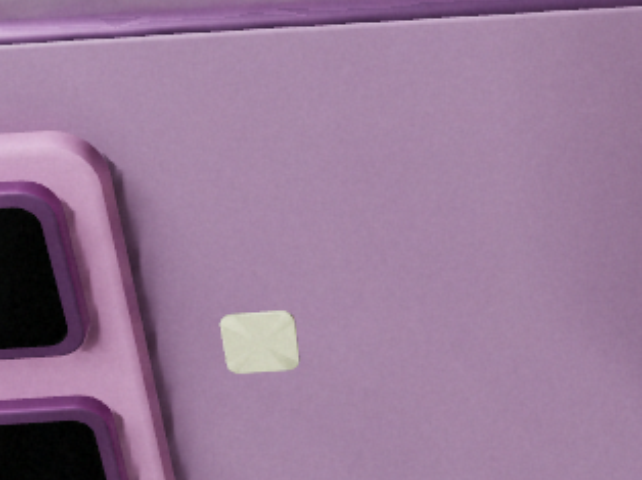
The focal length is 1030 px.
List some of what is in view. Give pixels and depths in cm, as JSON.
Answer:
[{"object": "phone", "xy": [591, 270], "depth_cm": 6.5}]

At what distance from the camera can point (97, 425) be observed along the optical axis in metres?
0.07

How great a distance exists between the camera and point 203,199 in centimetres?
6.2

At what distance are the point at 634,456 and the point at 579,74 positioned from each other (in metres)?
0.03

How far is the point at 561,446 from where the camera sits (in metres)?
0.07

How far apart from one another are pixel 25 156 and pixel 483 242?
0.03 meters

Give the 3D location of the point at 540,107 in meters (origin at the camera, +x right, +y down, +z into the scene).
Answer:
(0.013, -0.008, 0.058)

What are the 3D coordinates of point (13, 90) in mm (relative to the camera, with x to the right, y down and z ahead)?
(-17, -8, 59)

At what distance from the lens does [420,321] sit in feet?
0.22

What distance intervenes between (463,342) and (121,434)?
0.02 m

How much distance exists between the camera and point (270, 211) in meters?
0.06

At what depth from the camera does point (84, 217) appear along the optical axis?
61 millimetres

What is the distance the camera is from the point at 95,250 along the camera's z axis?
0.06 metres

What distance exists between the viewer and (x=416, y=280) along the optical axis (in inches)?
2.57
